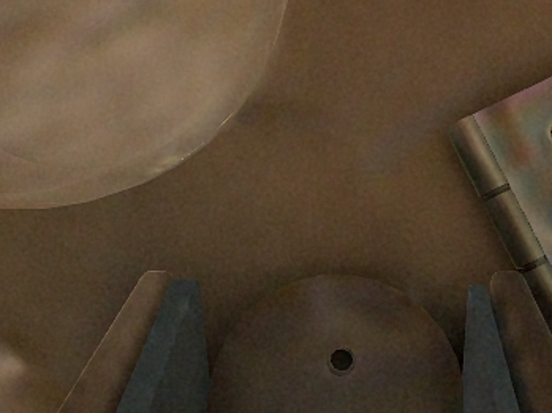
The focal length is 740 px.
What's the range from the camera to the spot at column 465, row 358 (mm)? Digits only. 90
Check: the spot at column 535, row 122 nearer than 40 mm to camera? no
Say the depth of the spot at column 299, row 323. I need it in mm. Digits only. 96
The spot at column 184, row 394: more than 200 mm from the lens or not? no
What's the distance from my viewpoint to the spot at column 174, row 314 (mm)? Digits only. 84
